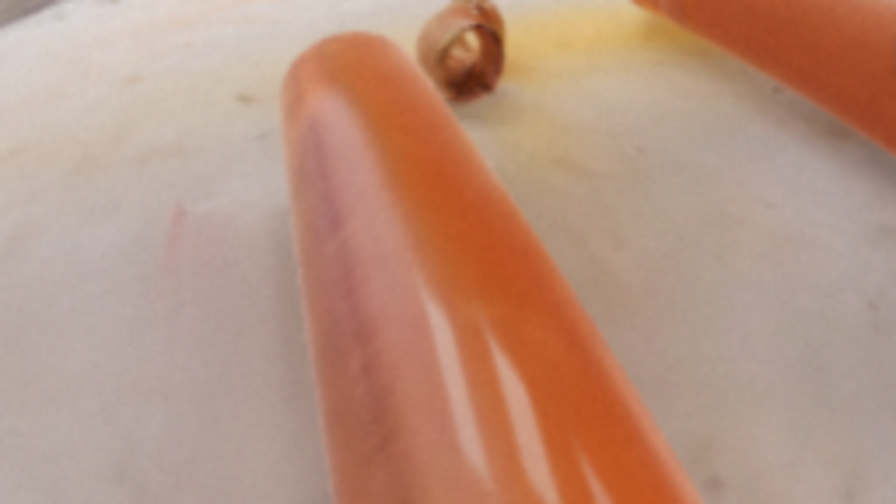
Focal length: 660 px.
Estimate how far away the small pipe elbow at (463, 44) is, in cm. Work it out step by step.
Real size ≈ 8.6 cm
Endpoints: (440, 11), (494, 87)
Apparent size = √((494 − 440)² + (87 − 11)²) = 93 px
Depth = focal length × real size / apparent size = 660 × 8.6 / 93 = 61.0 cm
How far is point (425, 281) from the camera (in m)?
0.21
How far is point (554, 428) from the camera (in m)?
0.15
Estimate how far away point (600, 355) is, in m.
0.19
